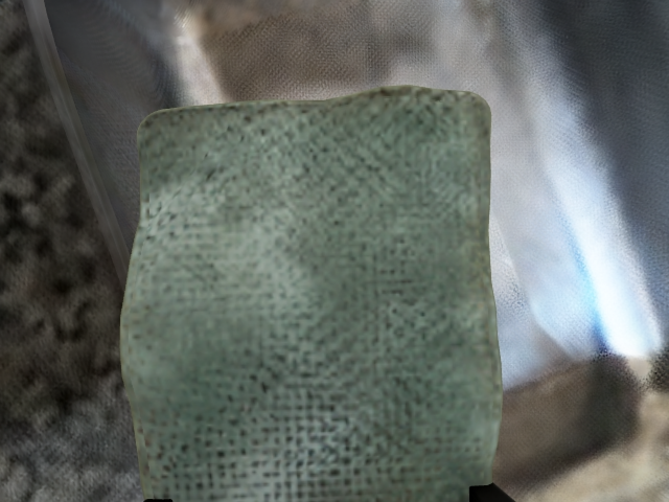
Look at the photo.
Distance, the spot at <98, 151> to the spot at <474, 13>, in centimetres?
About 28.3 cm
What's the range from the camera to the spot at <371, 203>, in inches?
About 3.4 in
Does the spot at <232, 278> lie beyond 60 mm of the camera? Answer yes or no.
Yes
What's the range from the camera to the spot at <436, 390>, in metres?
About 0.085 m
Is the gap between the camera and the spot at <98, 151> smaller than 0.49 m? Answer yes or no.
Yes
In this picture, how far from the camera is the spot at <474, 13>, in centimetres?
About 35.2 cm
